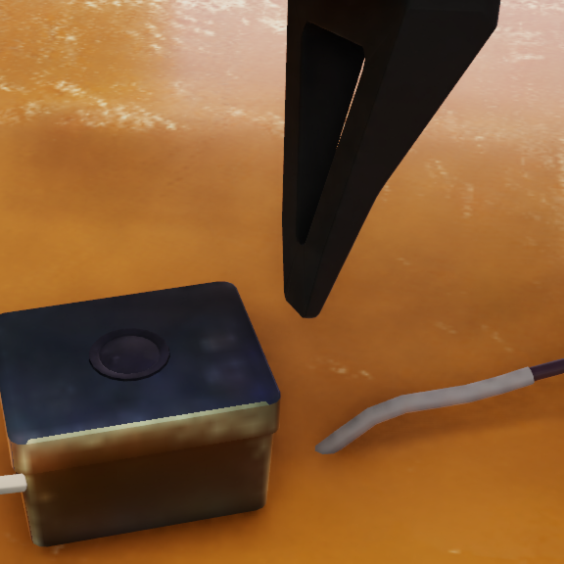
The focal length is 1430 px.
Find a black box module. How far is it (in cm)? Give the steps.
Position in the image: (88, 390)
Endpoints: (6, 433), (277, 386)
Span in pixels = sqrt((277 - 6)**2 + (433 - 386)**2) = 275 px
Real span ~ 5.3 cm
Distance from the camera = focal length * real span / span in pixels = 1430 * 5.3 / 275 = 27.6 cm
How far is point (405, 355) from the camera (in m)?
0.33
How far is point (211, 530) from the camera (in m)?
0.29
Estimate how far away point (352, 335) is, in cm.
33.7
